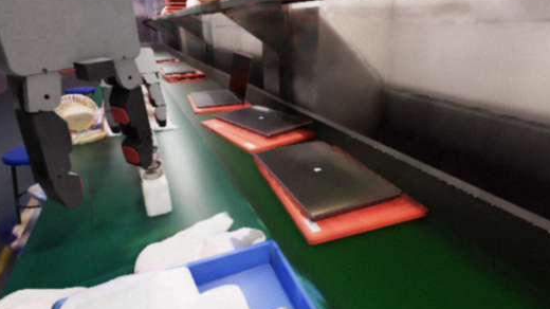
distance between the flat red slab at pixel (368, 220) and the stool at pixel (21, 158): 75.2 inches
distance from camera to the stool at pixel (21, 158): 67.5 inches
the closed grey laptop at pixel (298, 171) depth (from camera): 29.8 inches
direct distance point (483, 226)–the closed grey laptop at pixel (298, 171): 15.5 inches
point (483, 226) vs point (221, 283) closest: point (221, 283)
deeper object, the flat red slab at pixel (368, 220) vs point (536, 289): the flat red slab at pixel (368, 220)
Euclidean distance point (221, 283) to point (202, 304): 4.1 inches
